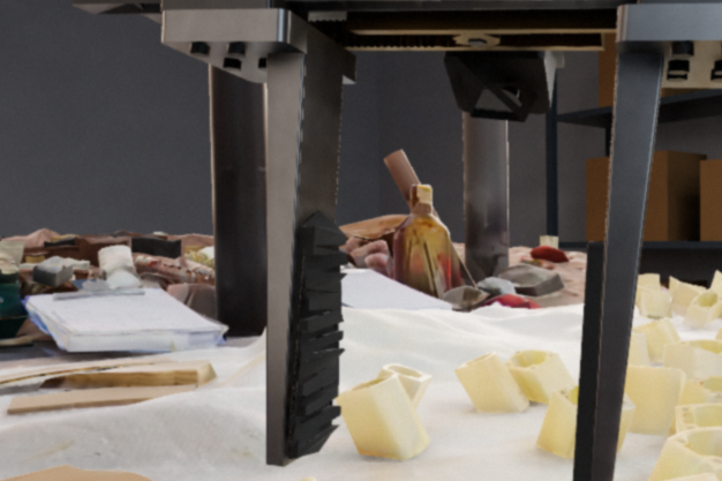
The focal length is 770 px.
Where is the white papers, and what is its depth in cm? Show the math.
Pixel: (155, 324)
Edge pixels: (28, 314), (208, 317)
Span in the image = √((208 - 28)² + (317 - 314)²) = 180 px
Actual span ≈ 18.2 cm
Depth = focal length × actual span / span in the image = 770 × 18.2 / 180 = 77.9 cm
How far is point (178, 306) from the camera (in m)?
0.85
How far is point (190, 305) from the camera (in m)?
0.91
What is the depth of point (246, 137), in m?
0.87
